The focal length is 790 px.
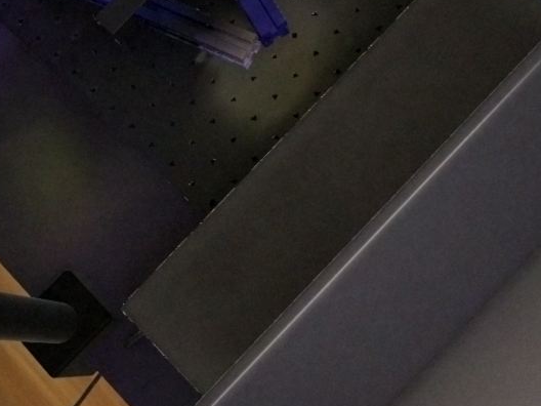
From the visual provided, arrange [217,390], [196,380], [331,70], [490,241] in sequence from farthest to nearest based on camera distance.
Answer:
[331,70]
[196,380]
[490,241]
[217,390]

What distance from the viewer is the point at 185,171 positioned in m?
0.667

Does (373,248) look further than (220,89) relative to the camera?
No

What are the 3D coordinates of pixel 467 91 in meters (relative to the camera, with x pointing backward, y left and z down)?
(-0.567, -0.141, -0.080)

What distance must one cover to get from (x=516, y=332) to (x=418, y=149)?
5.63 inches

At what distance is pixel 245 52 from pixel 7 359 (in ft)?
3.333

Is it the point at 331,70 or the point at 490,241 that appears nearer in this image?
the point at 490,241

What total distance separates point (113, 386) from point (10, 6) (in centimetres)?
35.8

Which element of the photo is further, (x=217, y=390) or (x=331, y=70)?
(x=331, y=70)

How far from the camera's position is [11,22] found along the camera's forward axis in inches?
28.30

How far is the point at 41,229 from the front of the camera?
68.8 cm

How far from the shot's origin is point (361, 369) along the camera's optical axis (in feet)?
1.372

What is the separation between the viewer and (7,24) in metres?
0.719

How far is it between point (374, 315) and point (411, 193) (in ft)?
0.266

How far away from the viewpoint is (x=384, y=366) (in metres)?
0.445

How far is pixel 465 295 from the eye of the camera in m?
0.469

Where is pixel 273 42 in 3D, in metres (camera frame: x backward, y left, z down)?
(-0.676, -0.002, -0.138)

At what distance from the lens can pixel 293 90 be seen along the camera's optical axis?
0.667 meters

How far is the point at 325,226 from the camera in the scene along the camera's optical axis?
56.3 centimetres

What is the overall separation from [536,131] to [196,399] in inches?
14.95

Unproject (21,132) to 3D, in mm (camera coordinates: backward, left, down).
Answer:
(-709, 226, -64)

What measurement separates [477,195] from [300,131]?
226mm

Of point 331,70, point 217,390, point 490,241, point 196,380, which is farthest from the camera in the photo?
point 331,70
